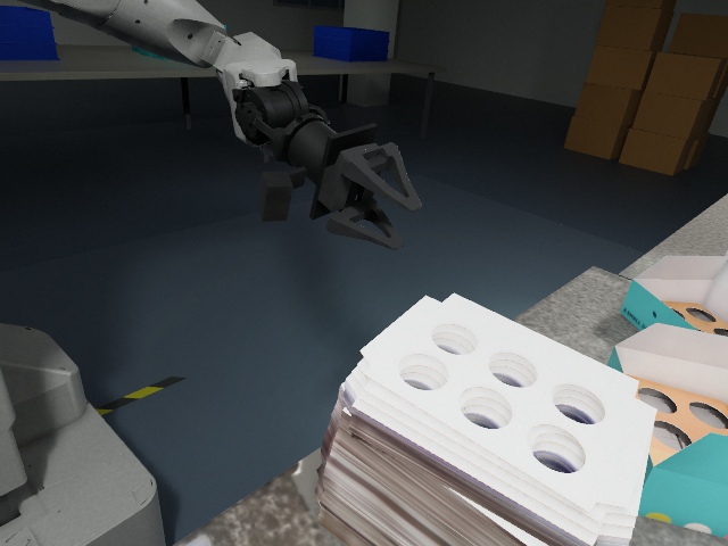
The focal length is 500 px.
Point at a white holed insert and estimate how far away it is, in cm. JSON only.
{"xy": [612, 452], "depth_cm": 37.7}
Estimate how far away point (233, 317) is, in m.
1.818
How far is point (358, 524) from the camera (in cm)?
41.1
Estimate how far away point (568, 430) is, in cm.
39.0
